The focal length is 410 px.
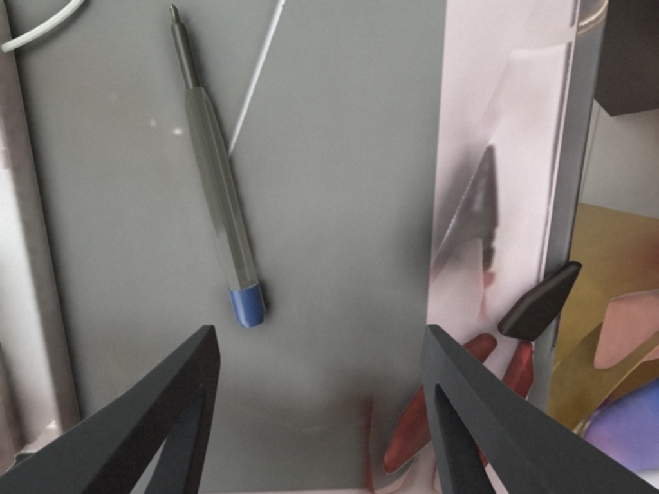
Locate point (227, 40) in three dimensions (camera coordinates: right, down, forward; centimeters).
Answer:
(-3.8, -7.7, 15.3)

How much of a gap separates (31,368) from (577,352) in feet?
1.470

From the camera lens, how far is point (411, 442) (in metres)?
0.186

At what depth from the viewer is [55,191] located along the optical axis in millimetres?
164

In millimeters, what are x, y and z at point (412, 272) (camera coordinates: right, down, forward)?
(36, 11, 177)

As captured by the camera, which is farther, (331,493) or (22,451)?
(331,493)

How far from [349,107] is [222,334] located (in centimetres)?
11.0

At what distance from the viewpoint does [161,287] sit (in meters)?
0.175

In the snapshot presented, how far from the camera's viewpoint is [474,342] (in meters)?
0.180

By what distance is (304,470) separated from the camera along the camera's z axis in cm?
20.0

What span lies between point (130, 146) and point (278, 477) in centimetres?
16.7

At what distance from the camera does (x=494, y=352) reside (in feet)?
0.617

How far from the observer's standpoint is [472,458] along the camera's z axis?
91mm

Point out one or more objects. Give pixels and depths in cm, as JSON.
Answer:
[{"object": "cream cord", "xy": [42, 29], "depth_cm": 14.5}, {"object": "red handled pliers", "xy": [527, 330], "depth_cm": 17.7}]

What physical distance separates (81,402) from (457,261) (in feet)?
0.595

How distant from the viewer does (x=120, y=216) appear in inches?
6.58

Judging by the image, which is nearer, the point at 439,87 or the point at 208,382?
the point at 208,382

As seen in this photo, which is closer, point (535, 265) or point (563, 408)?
point (535, 265)
